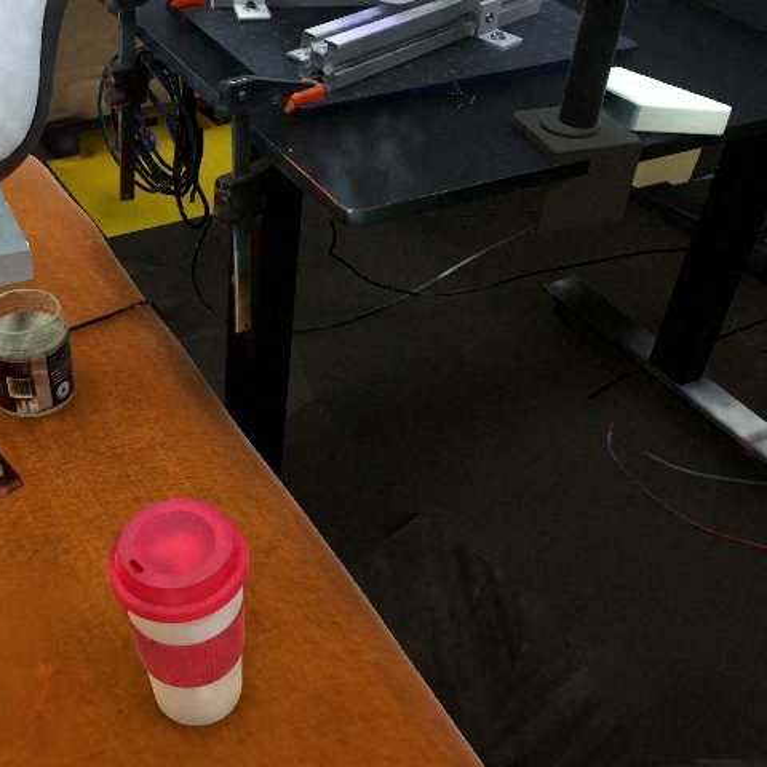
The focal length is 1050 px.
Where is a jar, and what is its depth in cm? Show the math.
Location: (42, 333)
Opposite edges: (18, 289), (36, 416)
Span in pixels = √((36 − 18)² + (416 − 289)²) = 128 px
Actual span ≈ 13.0 cm
Distance from the camera = focal length × actual span / span in pixels = 1050 × 13.0 / 128 = 106.6 cm
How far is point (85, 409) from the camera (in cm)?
108.8
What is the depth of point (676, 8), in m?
1.21
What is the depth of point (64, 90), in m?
2.35
